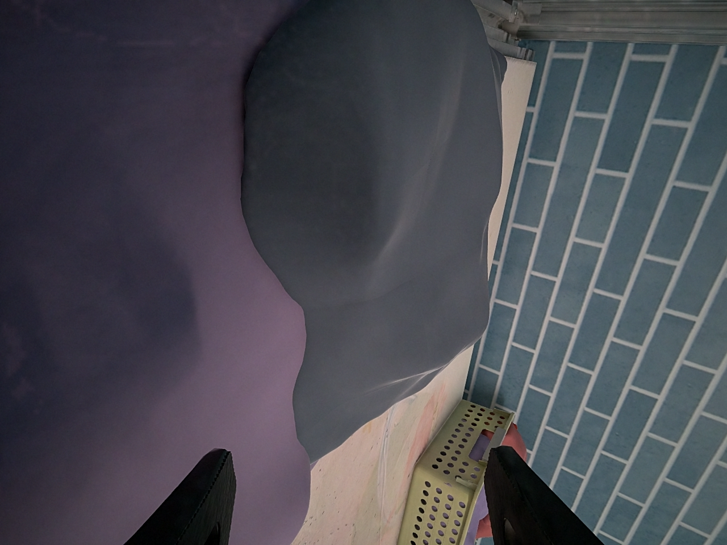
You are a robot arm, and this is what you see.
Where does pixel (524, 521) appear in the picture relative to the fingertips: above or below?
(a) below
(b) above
(a)
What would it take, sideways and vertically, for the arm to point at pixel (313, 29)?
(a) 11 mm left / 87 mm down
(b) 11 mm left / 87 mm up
(b)
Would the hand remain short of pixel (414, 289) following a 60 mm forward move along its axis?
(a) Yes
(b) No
(a)
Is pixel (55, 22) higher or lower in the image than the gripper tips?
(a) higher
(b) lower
(a)
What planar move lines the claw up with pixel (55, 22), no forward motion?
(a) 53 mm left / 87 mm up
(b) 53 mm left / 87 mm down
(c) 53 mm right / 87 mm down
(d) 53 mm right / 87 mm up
(a)
